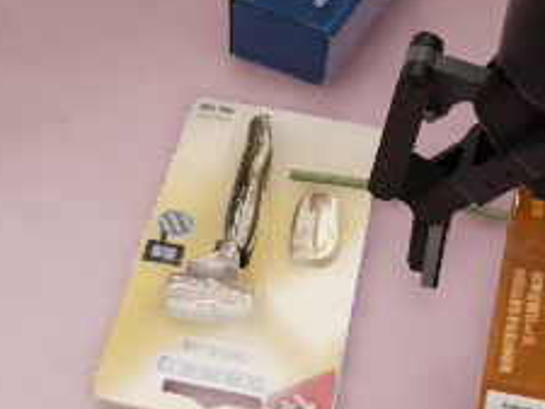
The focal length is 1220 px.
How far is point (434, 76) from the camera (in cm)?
40.9
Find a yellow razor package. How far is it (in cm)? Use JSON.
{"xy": [282, 291], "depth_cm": 52.3}
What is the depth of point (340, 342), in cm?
50.8
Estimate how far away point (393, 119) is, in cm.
41.9
